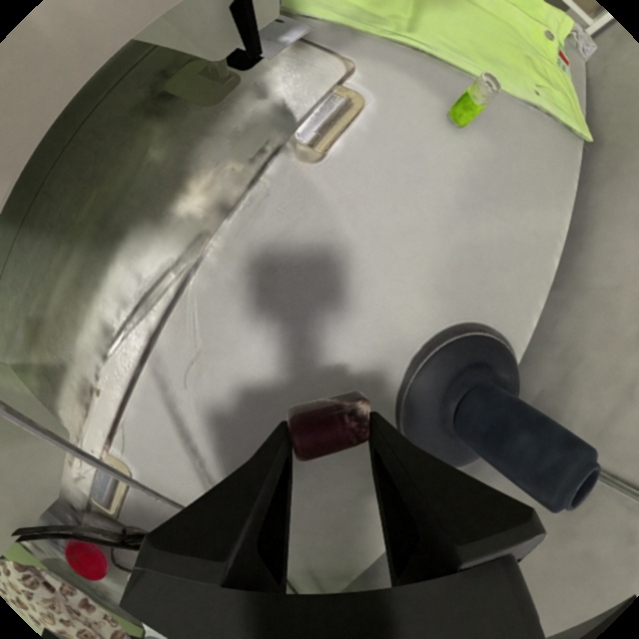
Distance from camera to the red pincushion seen at (98, 561): does it exceed 6 centimeters? Return a boolean.

true

What is the depth value of point (51, 297)? I need it in cm. Round it.

16

Which would the camera see as farther away: the dark blue-grey hollow cylinder seen at (560, 452) or point (81, 145)?

point (81, 145)

Work out how far the dark blue-grey hollow cylinder seen at (560, 452) is from the red pincushion seen at (98, 561). I need it in cm. Round it.

37

